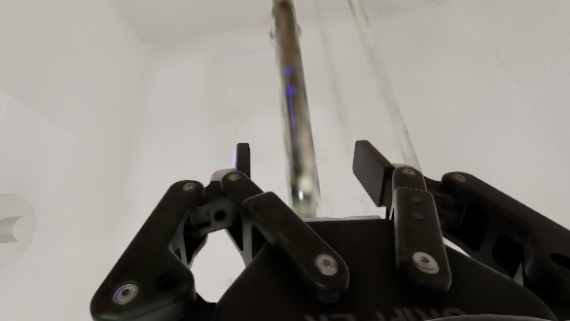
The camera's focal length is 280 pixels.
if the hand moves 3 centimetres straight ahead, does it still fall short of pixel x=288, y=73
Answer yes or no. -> Yes
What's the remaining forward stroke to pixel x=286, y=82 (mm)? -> 45 millimetres
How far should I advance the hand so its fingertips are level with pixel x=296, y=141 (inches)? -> 0.4 inches
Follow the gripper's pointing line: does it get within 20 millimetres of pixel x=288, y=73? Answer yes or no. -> No
